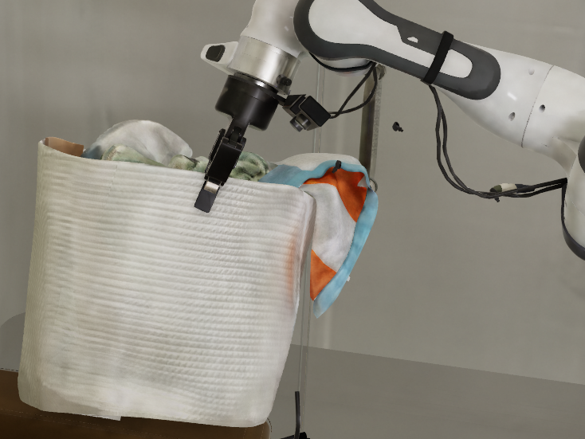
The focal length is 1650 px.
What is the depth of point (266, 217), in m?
2.20
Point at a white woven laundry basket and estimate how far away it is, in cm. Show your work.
Pixel: (115, 261)
Edges: (29, 271), (298, 305)
Apparent size = sqrt((298 - 29)^2 + (305 - 271)^2) = 271 px
Actual size: about 37.4 cm
Distance from the camera = focal length * actual size / apparent size = 1650 * 37.4 / 271 = 227.7 cm
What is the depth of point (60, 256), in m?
2.20
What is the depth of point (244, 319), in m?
2.18
